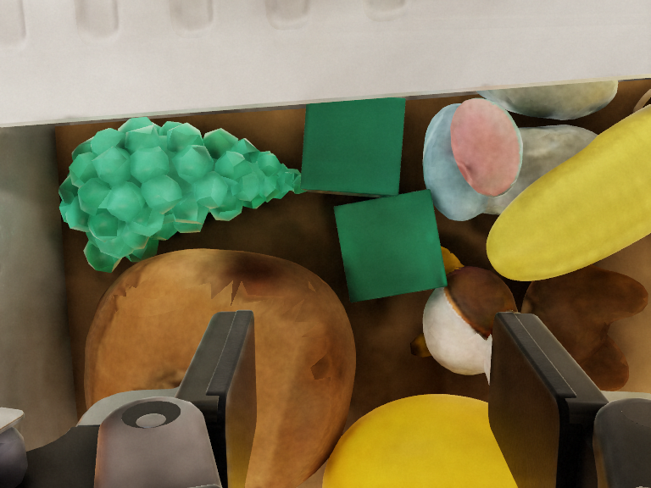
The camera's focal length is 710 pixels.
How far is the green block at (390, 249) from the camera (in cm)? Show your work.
True size: about 2.9 cm
Edge pixels: (381, 197), (399, 294)
Apparent size = sqrt((399 - 381)^2 + (294 - 197)^2) = 99 px
Depth = focal length * true size / apparent size = 710 * 2.9 / 99 = 20.8 cm
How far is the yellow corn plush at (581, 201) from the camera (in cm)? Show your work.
True size: about 2.9 cm
Edge pixels: (558, 165), (614, 252)
Apparent size = sqrt((614 - 558)^2 + (252 - 165)^2) = 103 px
Depth = focal length * true size / apparent size = 710 * 2.9 / 103 = 20.0 cm
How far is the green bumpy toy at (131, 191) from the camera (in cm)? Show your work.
True size: about 6.0 cm
Edge pixels: (63, 220), (249, 141)
Apparent size = sqrt((249 - 63)^2 + (220 - 141)^2) = 202 px
Depth = focal length * true size / apparent size = 710 * 6.0 / 202 = 21.1 cm
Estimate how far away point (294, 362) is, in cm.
18.6
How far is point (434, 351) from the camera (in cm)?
21.4
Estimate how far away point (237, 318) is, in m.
0.12
